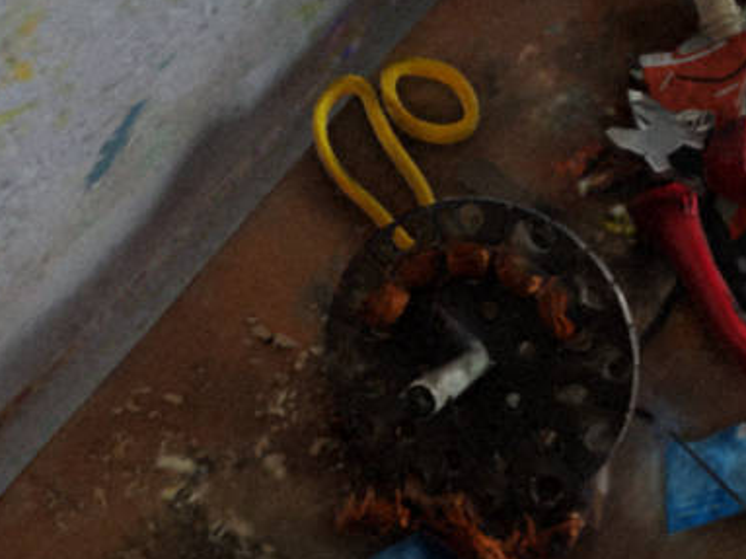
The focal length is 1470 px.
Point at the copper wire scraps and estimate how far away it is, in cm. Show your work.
Pixel: (369, 503)
Edge pixels: (335, 504), (574, 544)
Apparent size = √((574 - 335)² + (544 - 504)²) = 242 px
Real size ≈ 10.7 cm
Distance = focal length · real size / apparent size = 1470 · 10.7 / 242 = 65.0 cm
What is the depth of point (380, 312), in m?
0.64
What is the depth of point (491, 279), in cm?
62.5
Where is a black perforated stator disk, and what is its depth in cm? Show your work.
Pixel: (456, 293)
Edge pixels: (331, 301), (634, 405)
Apparent size = √((634 - 331)² + (405 - 301)²) = 320 px
Real size ≈ 14.2 cm
Distance = focal length · real size / apparent size = 1470 · 14.2 / 320 = 65.2 cm
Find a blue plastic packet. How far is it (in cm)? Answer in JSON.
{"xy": [723, 480], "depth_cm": 65.2}
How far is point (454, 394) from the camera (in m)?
0.59
